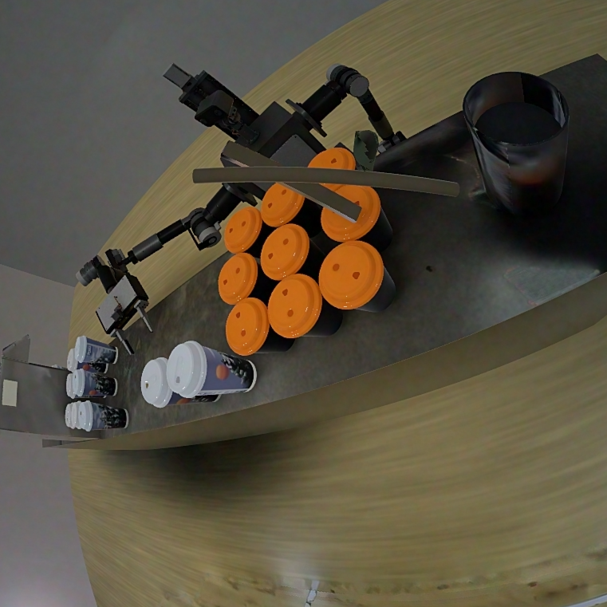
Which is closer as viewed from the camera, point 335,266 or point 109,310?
point 335,266

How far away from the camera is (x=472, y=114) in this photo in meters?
0.30

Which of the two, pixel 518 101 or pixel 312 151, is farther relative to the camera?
pixel 312 151

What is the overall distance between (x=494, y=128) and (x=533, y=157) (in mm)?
88

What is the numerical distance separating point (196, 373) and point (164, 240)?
35.11 inches

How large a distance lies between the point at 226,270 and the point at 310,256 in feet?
0.51

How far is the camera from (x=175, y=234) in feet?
3.86

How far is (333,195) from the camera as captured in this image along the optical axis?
1.191 ft

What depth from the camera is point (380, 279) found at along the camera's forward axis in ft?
1.20

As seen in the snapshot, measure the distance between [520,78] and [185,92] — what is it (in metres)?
1.05

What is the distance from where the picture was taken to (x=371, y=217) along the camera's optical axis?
38.9 centimetres

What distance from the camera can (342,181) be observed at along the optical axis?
0.26 m

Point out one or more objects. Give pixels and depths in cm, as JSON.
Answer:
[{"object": "cup", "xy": [223, 372], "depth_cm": 48.9}, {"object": "dark utensil holder", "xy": [518, 155], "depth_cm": 24.6}]

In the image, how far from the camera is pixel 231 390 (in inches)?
20.45

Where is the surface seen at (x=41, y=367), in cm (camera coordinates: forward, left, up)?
(86.0, 94.1, -22.9)

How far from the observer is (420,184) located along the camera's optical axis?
0.857ft

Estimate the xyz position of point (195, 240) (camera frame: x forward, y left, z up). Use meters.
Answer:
(1.149, 0.412, 0.240)

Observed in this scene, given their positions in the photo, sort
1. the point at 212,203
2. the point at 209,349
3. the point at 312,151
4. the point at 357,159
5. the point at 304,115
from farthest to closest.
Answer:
1. the point at 212,203
2. the point at 312,151
3. the point at 304,115
4. the point at 209,349
5. the point at 357,159
